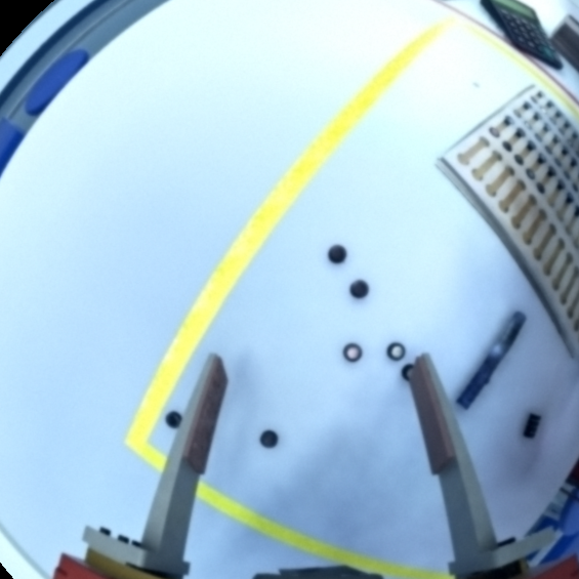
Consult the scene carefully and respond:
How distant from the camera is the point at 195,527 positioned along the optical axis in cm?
15.3

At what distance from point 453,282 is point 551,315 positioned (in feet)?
0.343

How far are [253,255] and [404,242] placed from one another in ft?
0.315

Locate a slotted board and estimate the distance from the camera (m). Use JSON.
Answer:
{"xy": [555, 233], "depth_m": 0.157}

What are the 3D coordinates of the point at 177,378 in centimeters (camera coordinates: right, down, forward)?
(-7.3, 5.6, 16.6)

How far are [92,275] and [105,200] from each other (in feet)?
0.195

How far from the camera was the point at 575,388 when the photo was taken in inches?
5.75

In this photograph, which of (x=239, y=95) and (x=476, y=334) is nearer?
(x=476, y=334)

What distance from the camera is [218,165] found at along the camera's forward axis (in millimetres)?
181

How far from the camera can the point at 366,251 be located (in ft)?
0.554

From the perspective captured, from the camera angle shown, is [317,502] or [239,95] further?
[239,95]

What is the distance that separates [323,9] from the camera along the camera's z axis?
7.95 inches

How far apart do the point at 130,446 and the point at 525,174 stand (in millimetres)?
381

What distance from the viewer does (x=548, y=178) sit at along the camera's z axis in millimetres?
167

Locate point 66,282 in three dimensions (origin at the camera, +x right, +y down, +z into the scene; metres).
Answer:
(-0.182, -0.009, 0.179)

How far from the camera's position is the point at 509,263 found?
0.163 meters

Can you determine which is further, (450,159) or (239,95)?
(239,95)

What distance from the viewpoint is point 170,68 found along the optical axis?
0.199 metres
